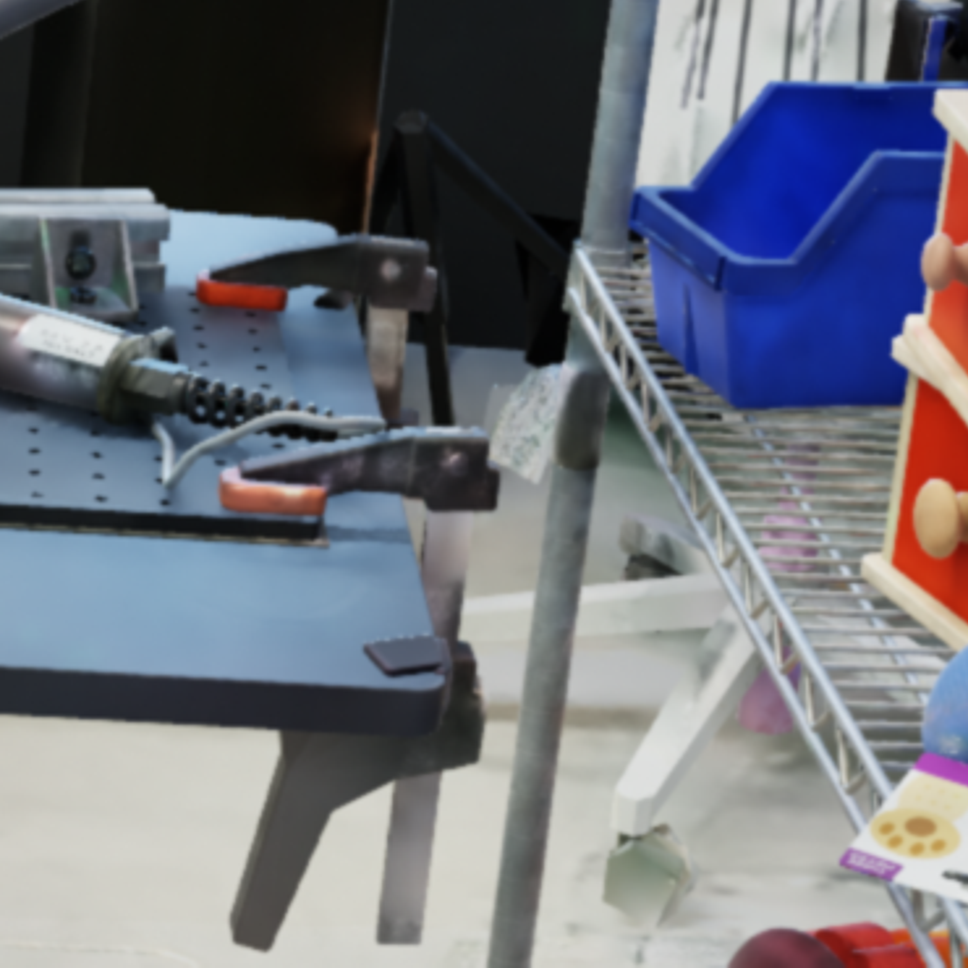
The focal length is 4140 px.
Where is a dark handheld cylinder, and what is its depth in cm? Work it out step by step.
Location: (27, 341)
Edge pixels: (64, 402), (84, 319)
Size in the image = sqrt((84 - 64)^2 + (402 - 319)^2) = 85 px
Actual size ≈ 3.6 cm
Distance = focal length * actual size / size in the image = 4140 * 3.6 / 85 = 175.3 cm
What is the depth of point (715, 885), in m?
3.178
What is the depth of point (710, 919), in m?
3.119
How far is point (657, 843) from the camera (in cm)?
309.0
